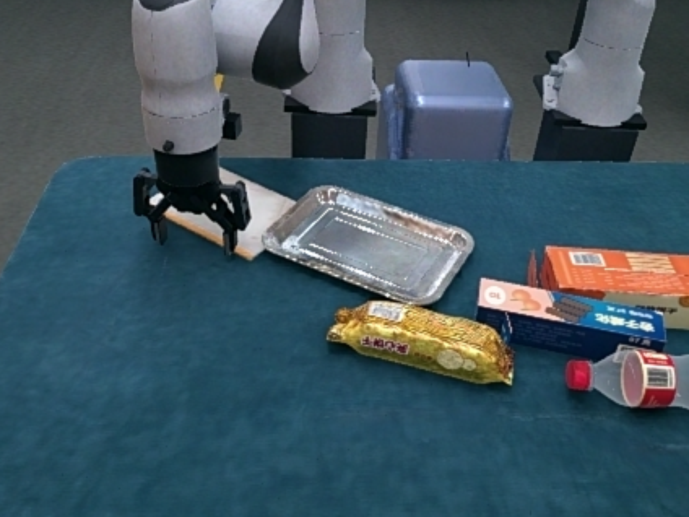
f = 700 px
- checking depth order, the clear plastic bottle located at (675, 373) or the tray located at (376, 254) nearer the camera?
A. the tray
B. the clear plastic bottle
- B.
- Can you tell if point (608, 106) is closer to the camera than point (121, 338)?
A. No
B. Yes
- A.
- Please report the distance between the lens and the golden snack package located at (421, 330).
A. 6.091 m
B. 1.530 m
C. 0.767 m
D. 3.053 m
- C.
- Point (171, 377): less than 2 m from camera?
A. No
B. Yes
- B.
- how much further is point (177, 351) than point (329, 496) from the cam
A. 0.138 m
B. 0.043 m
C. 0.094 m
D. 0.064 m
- A.
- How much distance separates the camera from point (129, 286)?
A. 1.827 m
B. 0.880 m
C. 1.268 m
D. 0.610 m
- B.
